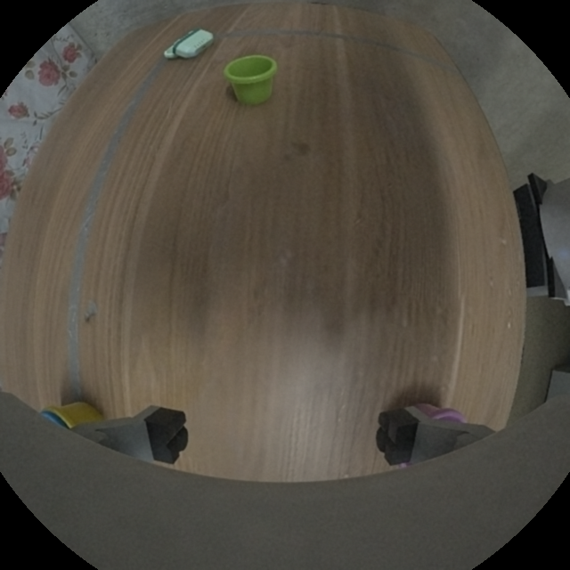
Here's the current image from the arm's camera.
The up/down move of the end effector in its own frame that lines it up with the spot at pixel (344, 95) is 26.2 cm up.
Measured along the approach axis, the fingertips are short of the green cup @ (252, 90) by 5.5 cm.
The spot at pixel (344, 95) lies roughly 27.9 cm from the fingertips.
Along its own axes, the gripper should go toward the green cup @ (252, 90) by 2.8 cm to the left and 24.0 cm up.
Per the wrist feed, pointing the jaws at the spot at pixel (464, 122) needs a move up.
